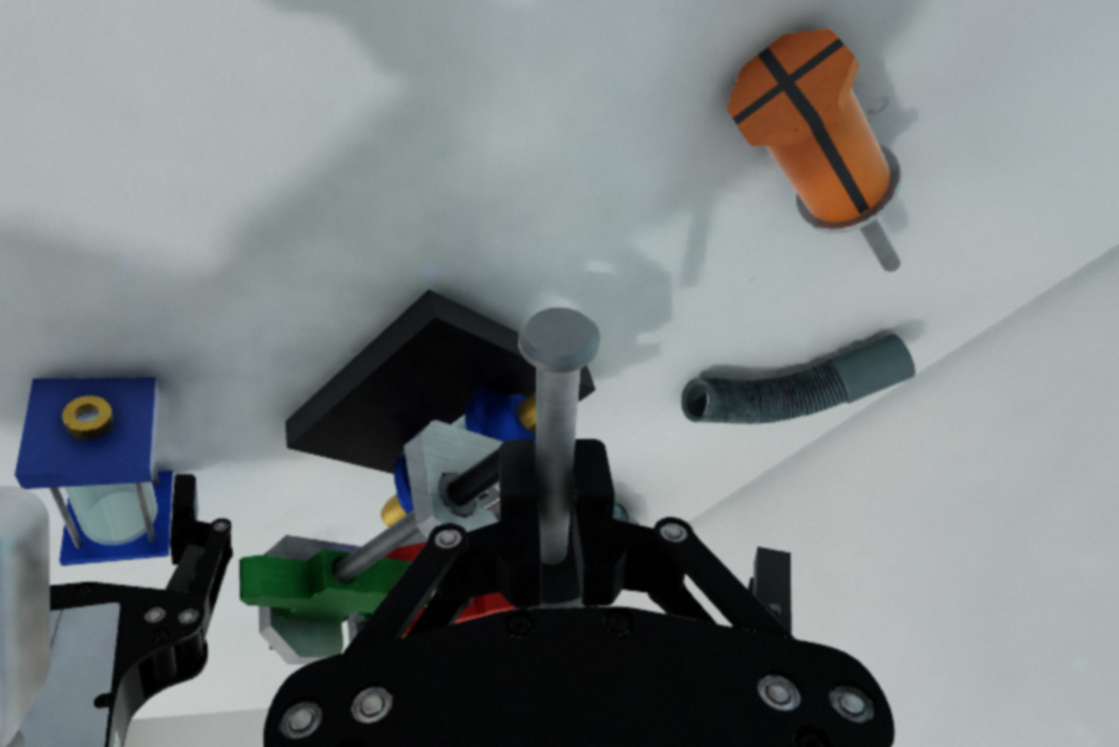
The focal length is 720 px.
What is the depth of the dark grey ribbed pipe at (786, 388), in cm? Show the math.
True size ~ 13.2 cm
Edges: (683, 412), (912, 360)
Size in pixels = sqrt((912 - 683)**2 + (412 - 360)**2) = 235 px
Distance = focal length * true size / size in pixels = 720 * 13.2 / 235 = 40.4 cm
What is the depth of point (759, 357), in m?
0.416
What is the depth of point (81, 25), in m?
0.194
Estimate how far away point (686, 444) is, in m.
0.488
